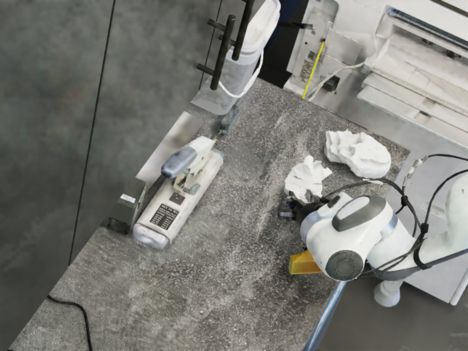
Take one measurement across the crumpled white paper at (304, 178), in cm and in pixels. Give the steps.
Real span ≈ 7.7 cm
Edges: (290, 171), (322, 187)
Apparent span = √((322 - 290)² + (187 - 171)²) = 36 px
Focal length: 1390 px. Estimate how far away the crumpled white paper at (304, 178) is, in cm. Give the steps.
Depth = focal length × real span / apparent span = 1390 × 7.7 / 36 = 297.3 cm
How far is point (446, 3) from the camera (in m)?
3.274
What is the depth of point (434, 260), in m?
2.624
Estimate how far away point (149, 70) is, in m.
1.913
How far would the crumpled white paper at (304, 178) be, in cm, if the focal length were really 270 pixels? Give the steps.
Depth = focal length × real span / apparent span = 270 × 7.7 / 36 = 57.8 cm
